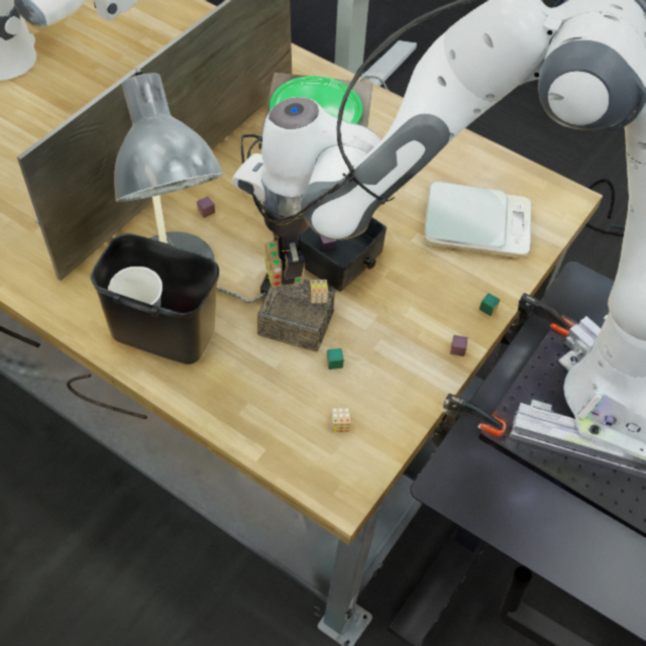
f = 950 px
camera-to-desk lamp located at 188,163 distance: 1.28 metres
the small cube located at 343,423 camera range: 1.54 metres
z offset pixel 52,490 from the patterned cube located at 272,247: 0.67 metres
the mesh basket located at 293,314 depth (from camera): 1.63 metres
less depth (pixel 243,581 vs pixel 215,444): pixel 215,444
